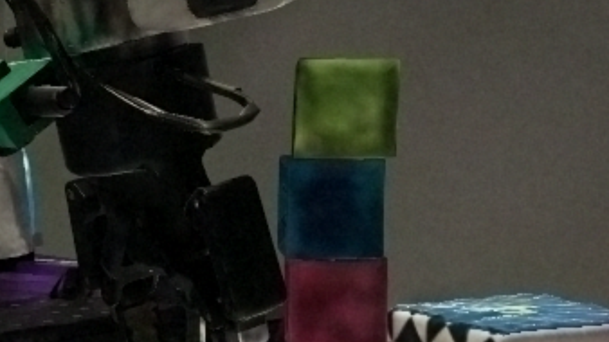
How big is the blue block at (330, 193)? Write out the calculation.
Physical span ≈ 5.3 cm
Edge pixels: (329, 258), (332, 158)
Span in the image = √((332 − 329)² + (258 − 158)²) = 100 px
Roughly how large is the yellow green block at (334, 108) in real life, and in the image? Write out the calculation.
Physical span ≈ 5.5 cm
Edge pixels: (293, 108), (397, 108)
Span in the image = 397 − 293 = 104 px
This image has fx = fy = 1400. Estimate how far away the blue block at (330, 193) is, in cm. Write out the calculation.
Depth = focal length × physical span ÷ span in the image = 1400 × 5.3 ÷ 100 = 74.2 cm
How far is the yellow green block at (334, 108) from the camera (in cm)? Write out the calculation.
Depth = focal length × physical span ÷ span in the image = 1400 × 5.5 ÷ 104 = 74.0 cm
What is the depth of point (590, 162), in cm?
167.9
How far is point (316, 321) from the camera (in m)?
0.758
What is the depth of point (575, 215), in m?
1.700
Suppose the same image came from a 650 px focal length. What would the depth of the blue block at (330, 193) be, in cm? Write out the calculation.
Depth = focal length × physical span ÷ span in the image = 650 × 5.3 ÷ 100 = 34.5 cm
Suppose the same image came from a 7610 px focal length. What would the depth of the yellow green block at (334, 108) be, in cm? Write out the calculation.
Depth = focal length × physical span ÷ span in the image = 7610 × 5.5 ÷ 104 = 402.5 cm
